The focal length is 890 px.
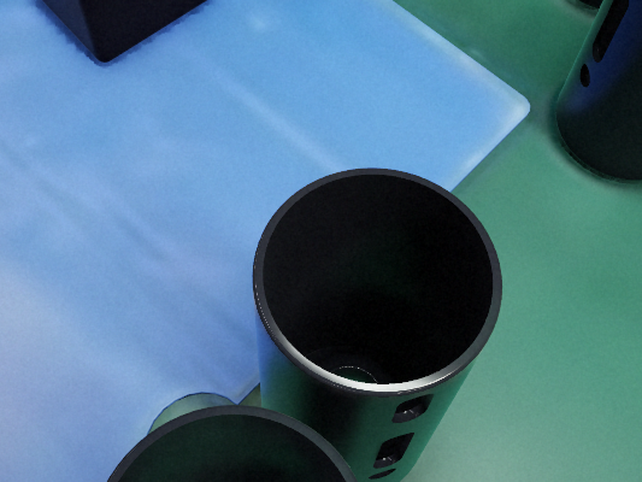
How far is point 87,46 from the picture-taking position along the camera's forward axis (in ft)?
1.10

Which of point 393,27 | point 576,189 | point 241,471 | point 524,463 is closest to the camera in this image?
point 241,471

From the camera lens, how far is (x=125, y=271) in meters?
0.30

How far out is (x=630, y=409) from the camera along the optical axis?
290mm

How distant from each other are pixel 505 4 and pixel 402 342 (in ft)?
0.54

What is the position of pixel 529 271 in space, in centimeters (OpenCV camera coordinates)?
(7.2, 1.1, 31.0)

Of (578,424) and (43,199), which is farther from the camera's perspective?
(43,199)

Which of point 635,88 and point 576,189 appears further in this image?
point 576,189

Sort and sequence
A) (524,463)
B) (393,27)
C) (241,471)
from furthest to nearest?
(393,27) > (524,463) > (241,471)

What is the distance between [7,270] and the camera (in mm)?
301

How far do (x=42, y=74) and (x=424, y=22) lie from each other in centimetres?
15.1

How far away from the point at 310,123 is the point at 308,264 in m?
0.12

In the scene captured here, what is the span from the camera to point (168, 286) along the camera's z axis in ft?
0.99

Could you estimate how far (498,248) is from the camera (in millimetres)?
314

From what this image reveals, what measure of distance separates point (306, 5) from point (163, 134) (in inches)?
3.23

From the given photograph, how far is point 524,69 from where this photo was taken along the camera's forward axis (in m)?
0.35

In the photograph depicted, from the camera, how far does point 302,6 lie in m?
0.36

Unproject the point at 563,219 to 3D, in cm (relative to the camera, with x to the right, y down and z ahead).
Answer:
(8.7, -0.8, 32.0)

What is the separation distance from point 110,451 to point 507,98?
193 millimetres

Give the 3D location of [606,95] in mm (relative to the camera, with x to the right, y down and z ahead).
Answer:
(95, -48, 297)

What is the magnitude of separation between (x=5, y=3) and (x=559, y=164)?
0.23m

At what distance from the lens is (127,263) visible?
0.997 feet

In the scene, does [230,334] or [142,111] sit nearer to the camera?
[230,334]
